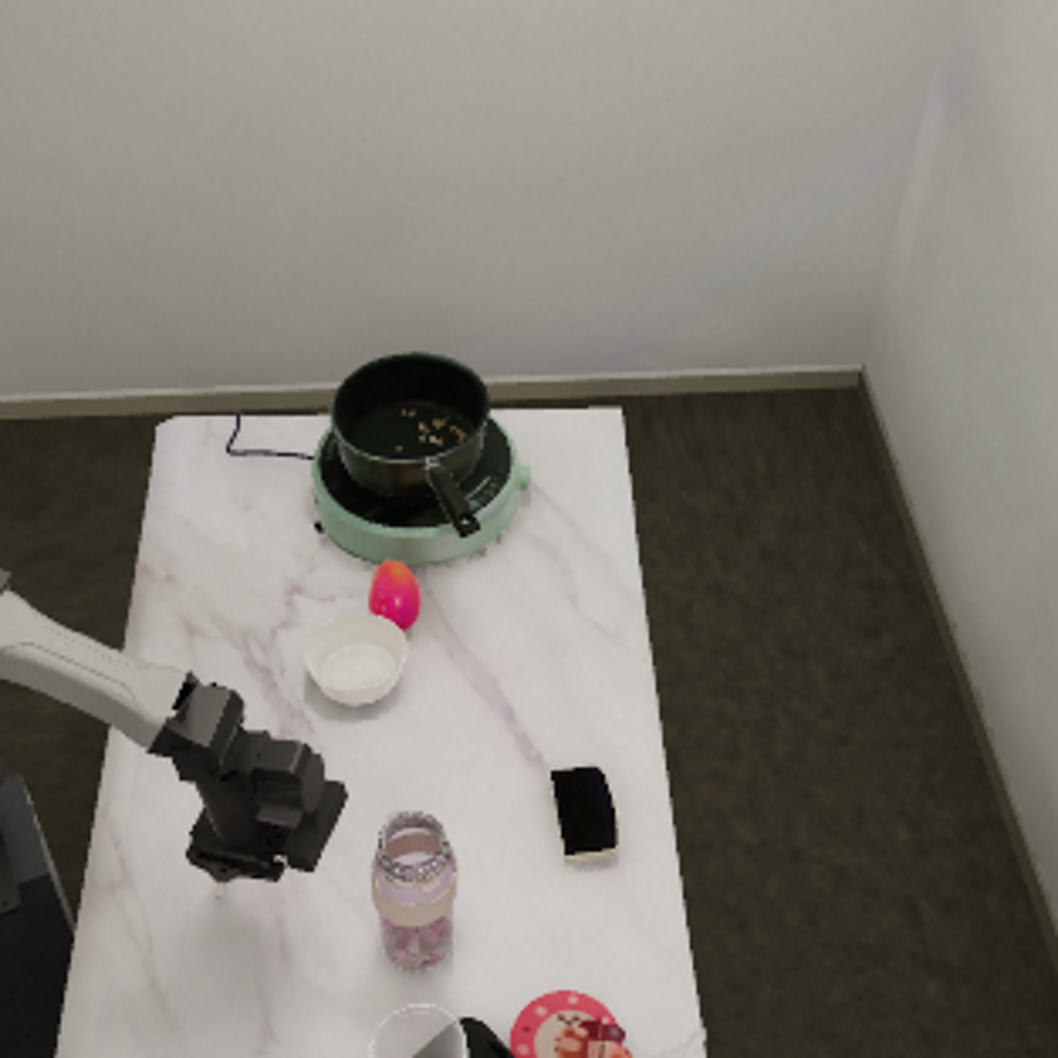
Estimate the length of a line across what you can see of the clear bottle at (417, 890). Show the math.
True size: about 8.2 cm
Edges: (372, 890), (455, 890)
Size in pixels = 455 - 372 = 83 px
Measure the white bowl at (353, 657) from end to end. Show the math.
True size: about 12.0 cm
Edges: (305, 660), (405, 660)
Size in pixels = 405 - 305 = 100 px
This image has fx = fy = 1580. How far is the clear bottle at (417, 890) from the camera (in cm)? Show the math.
Depth = focal length * true size / size in pixels = 1580 * 8.2 / 83 = 156.1 cm
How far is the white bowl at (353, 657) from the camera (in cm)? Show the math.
Depth = focal length * true size / size in pixels = 1580 * 12.0 / 100 = 189.6 cm
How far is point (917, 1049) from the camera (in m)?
2.389
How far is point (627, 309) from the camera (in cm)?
319.5
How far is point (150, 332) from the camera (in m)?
3.073
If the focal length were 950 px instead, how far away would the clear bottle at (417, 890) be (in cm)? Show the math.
Depth = focal length * true size / size in pixels = 950 * 8.2 / 83 = 93.9 cm
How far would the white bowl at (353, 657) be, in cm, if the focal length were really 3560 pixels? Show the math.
Depth = focal length * true size / size in pixels = 3560 * 12.0 / 100 = 427.2 cm
